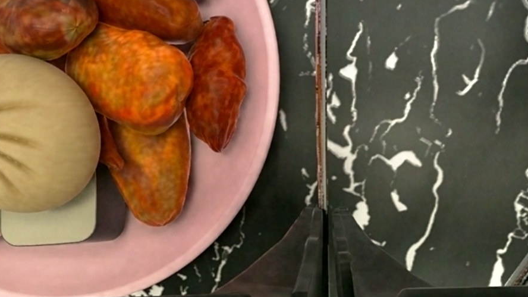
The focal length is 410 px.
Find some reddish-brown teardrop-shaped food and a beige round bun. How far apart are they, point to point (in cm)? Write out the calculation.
Reddish-brown teardrop-shaped food: at (40, 3), depth: about 15.0 cm
Beige round bun: at (9, 103), depth: about 13.9 cm
Difference in the image plane: about 3.8 cm
Depth difference = 15.0 - 13.9 = 1.1 cm
Straight-line distance = sqrt(difference in the image plane^2 + depth difference^2) = sqrt(3.8^2 + 1.1^2) = 4.0 cm
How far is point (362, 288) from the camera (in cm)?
7.9
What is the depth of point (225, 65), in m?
0.176
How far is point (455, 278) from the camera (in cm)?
20.5
